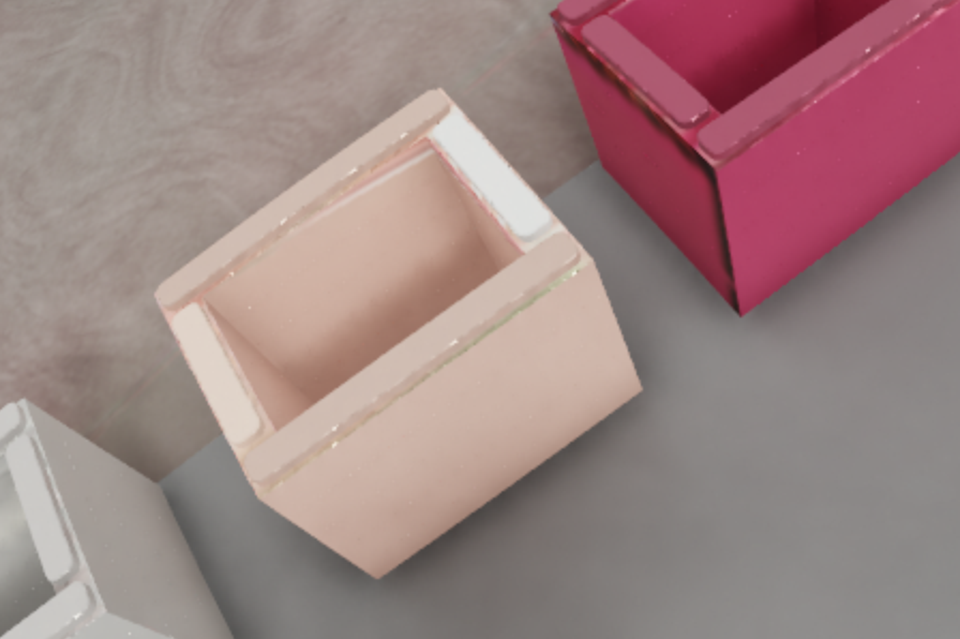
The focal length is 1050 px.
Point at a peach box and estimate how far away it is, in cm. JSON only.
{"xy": [352, 369], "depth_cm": 21.3}
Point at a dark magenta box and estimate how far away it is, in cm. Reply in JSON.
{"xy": [819, 3], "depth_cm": 19.9}
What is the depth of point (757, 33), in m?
0.199
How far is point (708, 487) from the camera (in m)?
0.183
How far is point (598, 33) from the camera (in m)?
0.170
